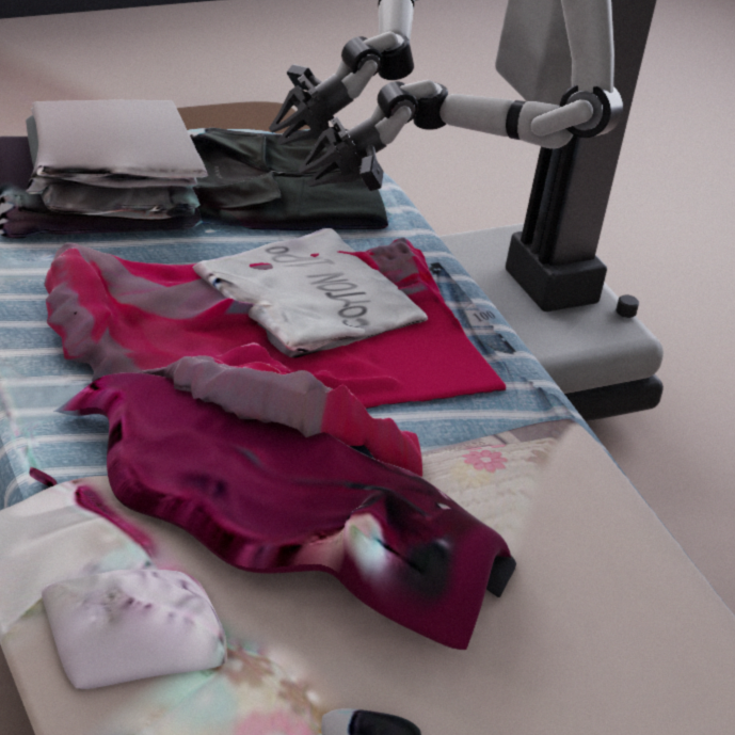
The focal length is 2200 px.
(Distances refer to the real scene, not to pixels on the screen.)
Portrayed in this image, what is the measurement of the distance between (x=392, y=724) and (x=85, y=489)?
623 millimetres

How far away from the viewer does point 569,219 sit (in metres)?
4.066

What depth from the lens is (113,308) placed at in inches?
136.21

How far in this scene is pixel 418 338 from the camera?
3.559m

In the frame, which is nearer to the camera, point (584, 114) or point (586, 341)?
point (584, 114)

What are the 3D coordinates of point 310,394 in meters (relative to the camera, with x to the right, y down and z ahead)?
(-0.081, 0.038, 3.168)

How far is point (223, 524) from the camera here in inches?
117.11

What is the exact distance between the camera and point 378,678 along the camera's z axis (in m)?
2.877

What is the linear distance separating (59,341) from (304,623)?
74.7 cm

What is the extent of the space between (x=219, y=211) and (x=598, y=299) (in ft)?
2.696

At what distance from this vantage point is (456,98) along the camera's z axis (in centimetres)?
364.3

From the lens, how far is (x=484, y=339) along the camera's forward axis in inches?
142.00

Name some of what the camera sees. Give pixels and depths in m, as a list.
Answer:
- lilac crumpled cloth (150, 634): 2.781 m
- maroon garment (333, 494): 3.042 m
- dark gray folded garment (184, 197): 3.704 m

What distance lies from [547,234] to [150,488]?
128.4 centimetres

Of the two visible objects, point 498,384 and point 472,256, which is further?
point 472,256

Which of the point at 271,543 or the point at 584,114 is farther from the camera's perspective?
the point at 584,114

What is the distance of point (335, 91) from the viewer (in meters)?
3.740

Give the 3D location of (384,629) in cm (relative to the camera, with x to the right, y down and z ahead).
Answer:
(2.3, 35.3, 296.2)
